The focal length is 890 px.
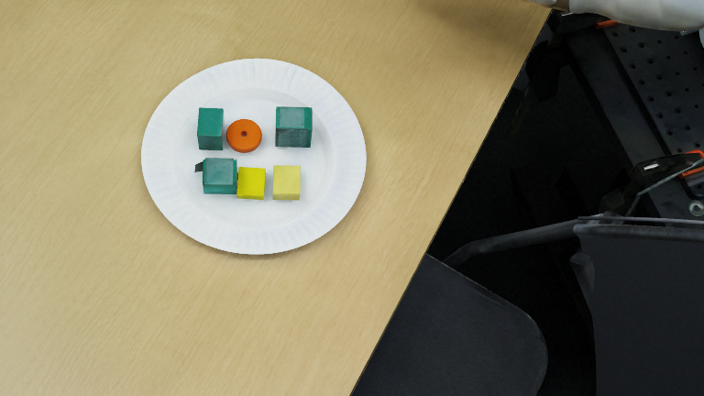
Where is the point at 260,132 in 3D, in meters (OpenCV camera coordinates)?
(-0.095, -0.068, 0.930)

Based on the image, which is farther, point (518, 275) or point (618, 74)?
point (518, 275)

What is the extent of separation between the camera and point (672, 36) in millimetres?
1165

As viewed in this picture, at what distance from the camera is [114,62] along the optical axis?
96.4cm

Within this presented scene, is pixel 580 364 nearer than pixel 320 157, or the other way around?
pixel 320 157

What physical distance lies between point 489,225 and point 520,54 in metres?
1.057

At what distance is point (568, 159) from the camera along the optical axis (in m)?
2.140

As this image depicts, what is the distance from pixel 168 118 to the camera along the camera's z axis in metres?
0.929

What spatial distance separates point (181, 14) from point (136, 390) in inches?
16.64

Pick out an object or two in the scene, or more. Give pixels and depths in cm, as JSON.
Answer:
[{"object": "orange disc", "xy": [245, 125], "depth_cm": 93.2}, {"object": "yellow block", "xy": [291, 183], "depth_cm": 90.2}, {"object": "green block", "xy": [214, 138], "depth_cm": 90.3}]

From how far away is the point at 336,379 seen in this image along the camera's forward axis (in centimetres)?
83.9

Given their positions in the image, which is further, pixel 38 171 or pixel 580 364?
pixel 580 364

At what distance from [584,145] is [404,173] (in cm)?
132.7

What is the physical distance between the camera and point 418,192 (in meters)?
0.931

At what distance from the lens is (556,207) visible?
6.407 feet

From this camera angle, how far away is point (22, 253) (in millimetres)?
863

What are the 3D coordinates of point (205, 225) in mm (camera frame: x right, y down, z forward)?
(-144, 28, 879)

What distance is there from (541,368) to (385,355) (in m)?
0.193
